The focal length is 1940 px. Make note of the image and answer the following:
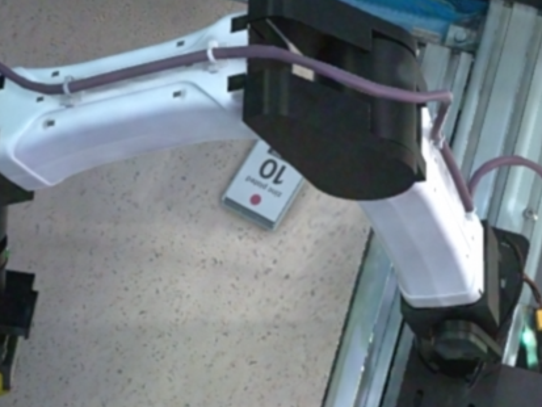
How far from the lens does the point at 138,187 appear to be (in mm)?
1536

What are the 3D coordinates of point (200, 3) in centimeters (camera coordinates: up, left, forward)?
(16.6, 5.9, 161.2)

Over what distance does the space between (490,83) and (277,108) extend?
1.881 feet

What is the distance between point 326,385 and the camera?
4.837ft

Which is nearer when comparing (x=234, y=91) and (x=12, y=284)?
(x=234, y=91)

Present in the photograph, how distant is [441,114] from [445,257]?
0.515ft

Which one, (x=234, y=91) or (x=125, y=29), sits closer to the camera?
(x=234, y=91)

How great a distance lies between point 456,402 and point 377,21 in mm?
411

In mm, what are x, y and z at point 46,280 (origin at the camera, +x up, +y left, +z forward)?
(-59, 172, 1497)

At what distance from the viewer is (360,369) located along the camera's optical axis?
59.12 inches

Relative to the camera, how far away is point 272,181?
1.530 metres

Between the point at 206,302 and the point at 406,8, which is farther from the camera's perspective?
the point at 406,8

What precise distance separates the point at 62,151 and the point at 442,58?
1.796ft

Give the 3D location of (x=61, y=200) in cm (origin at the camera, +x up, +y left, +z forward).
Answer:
(0.3, 16.5, 152.7)

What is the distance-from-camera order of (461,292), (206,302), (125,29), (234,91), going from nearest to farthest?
(234,91) → (461,292) → (206,302) → (125,29)

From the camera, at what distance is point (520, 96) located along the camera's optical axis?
1.604 meters

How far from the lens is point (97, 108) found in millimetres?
1132

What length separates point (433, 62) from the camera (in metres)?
1.623

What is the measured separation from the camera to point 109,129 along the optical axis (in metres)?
1.135

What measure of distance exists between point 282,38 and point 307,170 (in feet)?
0.264

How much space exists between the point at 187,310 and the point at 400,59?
0.418m

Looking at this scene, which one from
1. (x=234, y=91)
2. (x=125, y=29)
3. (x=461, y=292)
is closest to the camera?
(x=234, y=91)

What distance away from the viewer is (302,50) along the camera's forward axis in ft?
3.791
